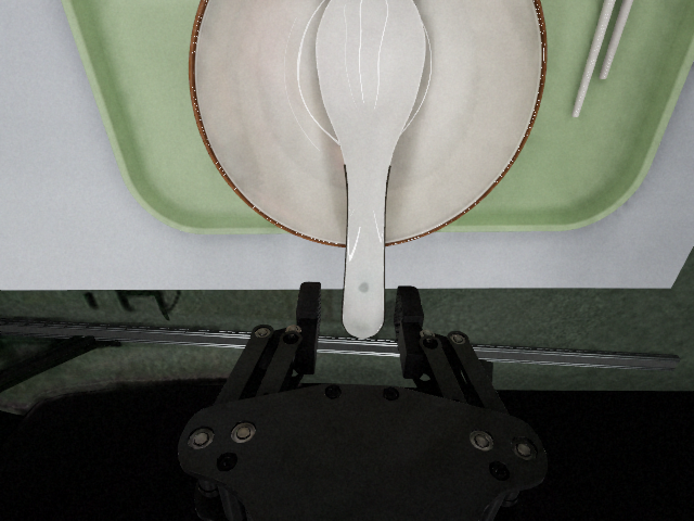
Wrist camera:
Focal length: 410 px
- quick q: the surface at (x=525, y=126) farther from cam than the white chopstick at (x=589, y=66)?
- no
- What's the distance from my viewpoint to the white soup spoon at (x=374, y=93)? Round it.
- 7 inches
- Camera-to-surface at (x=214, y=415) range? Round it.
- 4 inches
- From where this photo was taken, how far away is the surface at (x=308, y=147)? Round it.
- 8 inches
